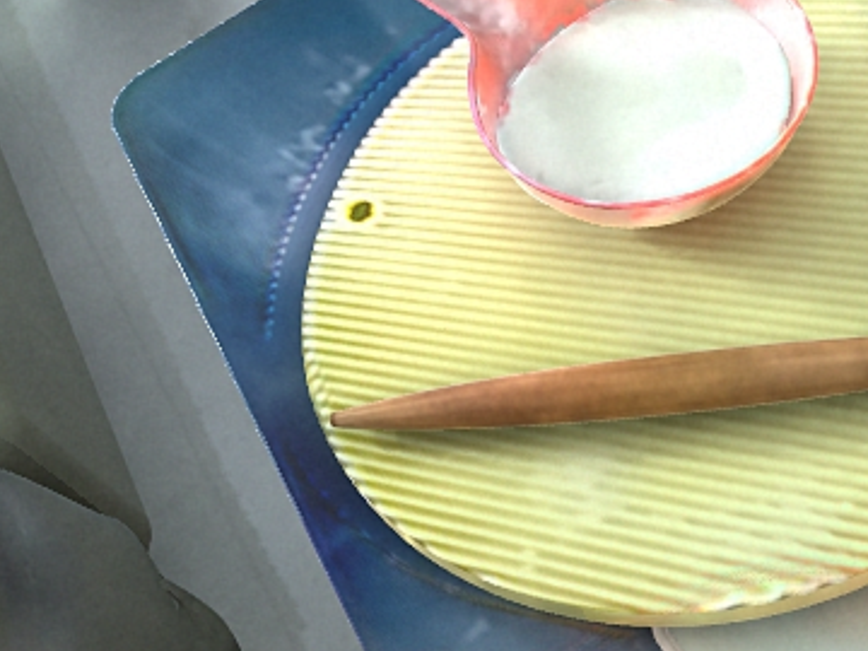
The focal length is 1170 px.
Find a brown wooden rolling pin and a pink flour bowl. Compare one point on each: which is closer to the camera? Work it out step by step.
Brown wooden rolling pin: pixel (861, 362), depth ≈ 52.2 cm
Pink flour bowl: pixel (625, 85), depth ≈ 62.0 cm
Depths: 52.2 < 62.0
Closer to the camera: brown wooden rolling pin
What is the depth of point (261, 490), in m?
1.556
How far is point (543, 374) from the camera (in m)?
0.571
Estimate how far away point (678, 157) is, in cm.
59.0
